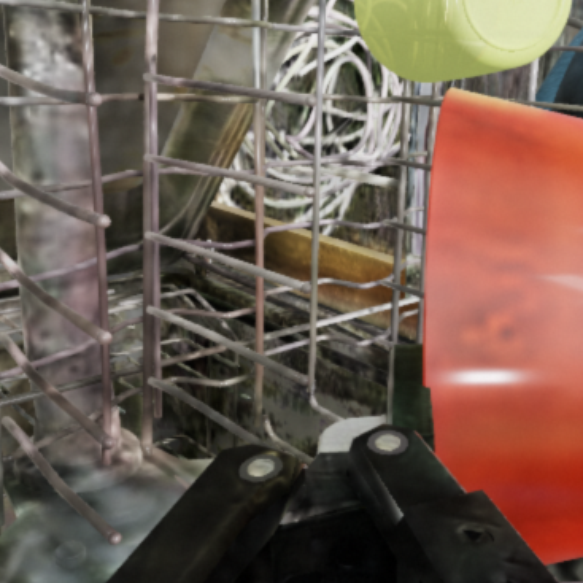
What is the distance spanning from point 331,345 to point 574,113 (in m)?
0.411

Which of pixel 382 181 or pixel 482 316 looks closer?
pixel 482 316

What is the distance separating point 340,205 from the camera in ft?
3.950

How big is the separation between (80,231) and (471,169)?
0.706 ft

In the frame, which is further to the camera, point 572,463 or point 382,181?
point 382,181

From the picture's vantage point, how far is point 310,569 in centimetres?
11.5

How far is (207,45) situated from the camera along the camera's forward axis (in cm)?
61.1

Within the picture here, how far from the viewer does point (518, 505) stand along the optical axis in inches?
5.88

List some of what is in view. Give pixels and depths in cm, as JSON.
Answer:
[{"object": "red bowl", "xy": [531, 399], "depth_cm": 14.1}]

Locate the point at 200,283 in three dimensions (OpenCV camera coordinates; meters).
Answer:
(-0.083, -0.009, 0.779)

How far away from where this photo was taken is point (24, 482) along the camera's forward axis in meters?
0.337

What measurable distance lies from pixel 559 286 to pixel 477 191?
2.4 cm

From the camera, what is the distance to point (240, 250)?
853 mm

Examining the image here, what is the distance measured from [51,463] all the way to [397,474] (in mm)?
254

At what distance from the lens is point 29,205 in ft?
1.041

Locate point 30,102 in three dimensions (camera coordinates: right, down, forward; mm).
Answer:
(-85, -63, 273)

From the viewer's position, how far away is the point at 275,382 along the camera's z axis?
0.697 metres
